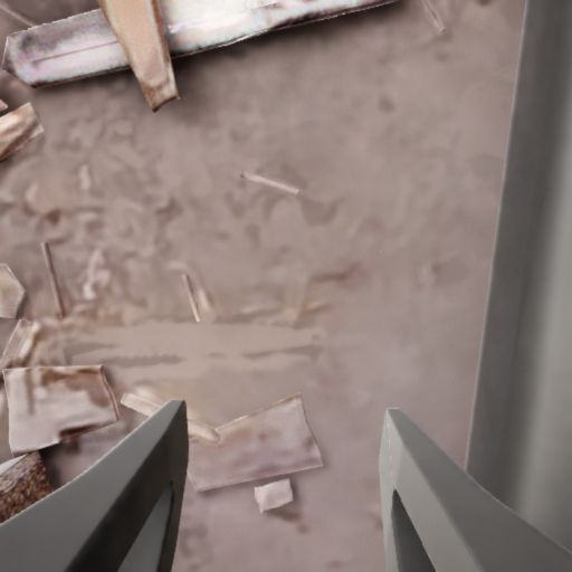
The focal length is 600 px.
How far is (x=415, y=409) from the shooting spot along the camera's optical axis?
10.60 inches

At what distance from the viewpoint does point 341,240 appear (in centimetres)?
26.3

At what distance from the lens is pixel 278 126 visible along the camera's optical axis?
260 millimetres

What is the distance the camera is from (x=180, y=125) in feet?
0.852

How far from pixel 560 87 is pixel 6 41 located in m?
0.221

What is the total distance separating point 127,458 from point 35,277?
0.656ft

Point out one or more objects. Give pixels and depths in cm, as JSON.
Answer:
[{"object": "wood chip", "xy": [287, 451], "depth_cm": 26.7}, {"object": "tan kindling", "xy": [139, 28], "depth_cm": 24.2}]

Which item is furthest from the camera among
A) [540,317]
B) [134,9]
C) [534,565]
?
[134,9]

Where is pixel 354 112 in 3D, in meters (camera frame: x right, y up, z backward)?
(0.030, 0.075, -0.261)

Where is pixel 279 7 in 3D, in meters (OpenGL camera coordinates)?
(-0.003, 0.116, -0.250)

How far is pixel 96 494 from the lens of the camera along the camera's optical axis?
74 millimetres

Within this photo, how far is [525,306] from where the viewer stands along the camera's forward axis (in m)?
0.173

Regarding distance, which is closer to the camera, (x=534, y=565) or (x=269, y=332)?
(x=534, y=565)

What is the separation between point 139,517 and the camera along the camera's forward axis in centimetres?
8.2

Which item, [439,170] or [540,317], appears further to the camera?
[439,170]

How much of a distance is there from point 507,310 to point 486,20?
0.145 meters

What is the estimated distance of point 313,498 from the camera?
10.67 inches

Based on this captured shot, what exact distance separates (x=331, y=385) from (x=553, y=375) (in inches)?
4.66
